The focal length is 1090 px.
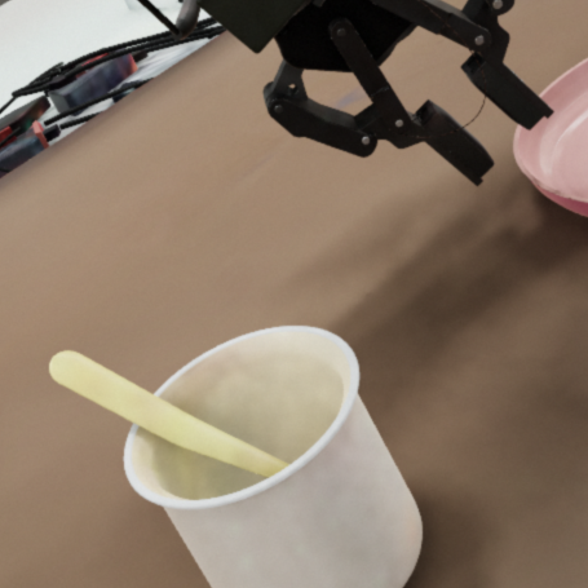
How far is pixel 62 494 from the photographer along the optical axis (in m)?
0.554

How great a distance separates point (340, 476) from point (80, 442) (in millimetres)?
243

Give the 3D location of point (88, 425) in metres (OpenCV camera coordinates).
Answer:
(-0.113, 0.072, 0.596)

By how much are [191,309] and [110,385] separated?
235 millimetres

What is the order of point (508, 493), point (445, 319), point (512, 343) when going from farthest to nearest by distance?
1. point (445, 319)
2. point (512, 343)
3. point (508, 493)

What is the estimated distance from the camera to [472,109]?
719 millimetres

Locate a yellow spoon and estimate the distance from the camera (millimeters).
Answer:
(131,396), 421 millimeters

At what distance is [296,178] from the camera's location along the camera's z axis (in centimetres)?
74.1

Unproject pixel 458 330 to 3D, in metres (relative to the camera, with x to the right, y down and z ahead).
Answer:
(0.080, 0.018, 0.533)

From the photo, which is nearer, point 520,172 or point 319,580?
point 319,580

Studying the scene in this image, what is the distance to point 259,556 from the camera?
0.384 m

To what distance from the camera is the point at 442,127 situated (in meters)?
0.547

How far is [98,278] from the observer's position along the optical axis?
739 mm

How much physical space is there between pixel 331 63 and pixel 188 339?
0.190m

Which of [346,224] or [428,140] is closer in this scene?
[428,140]

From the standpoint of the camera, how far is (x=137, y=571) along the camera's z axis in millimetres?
485

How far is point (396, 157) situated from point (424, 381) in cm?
23.6

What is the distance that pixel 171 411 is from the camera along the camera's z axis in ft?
1.389
